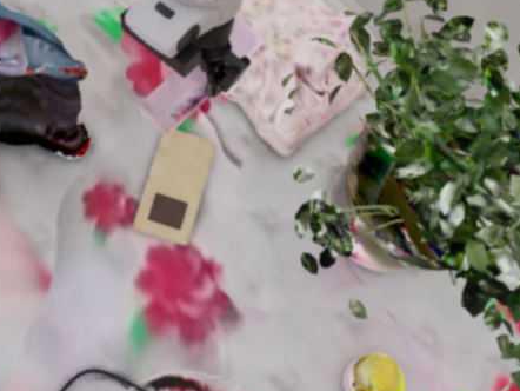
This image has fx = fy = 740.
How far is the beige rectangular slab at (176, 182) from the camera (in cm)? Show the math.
Physical size ≈ 15.5 cm
Endpoints: (159, 237), (192, 134)
Apparent size = √((192 − 159)² + (237 − 134)²) = 108 px
Depth = focal length × physical size ÷ apparent size = 740 × 15.5 ÷ 108 = 106.2 cm
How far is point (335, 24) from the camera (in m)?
1.072
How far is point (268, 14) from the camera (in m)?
1.072
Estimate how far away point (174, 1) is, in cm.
74.0
